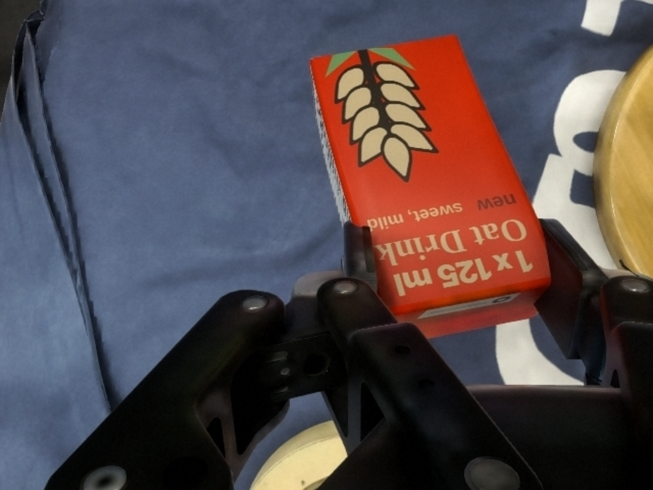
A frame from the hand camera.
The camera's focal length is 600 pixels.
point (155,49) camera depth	280 mm.
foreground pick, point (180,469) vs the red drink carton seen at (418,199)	Point (180,469).
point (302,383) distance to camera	122 mm.
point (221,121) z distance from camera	276 mm.
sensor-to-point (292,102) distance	281 mm.
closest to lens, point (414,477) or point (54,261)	Point (414,477).
